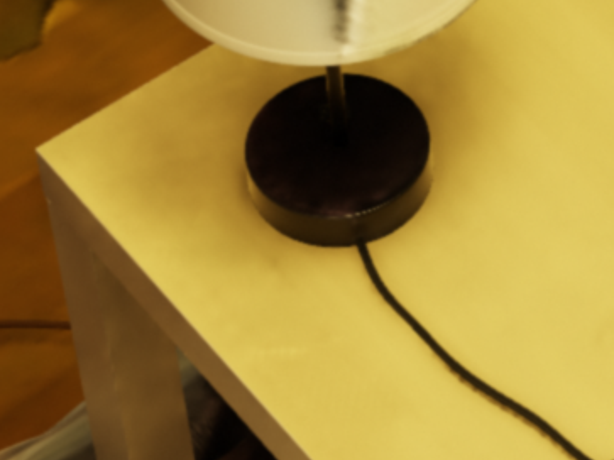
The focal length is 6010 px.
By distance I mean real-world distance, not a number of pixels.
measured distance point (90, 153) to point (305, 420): 26 centimeters
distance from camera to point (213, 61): 391 centimeters
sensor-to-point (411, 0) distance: 358 centimeters
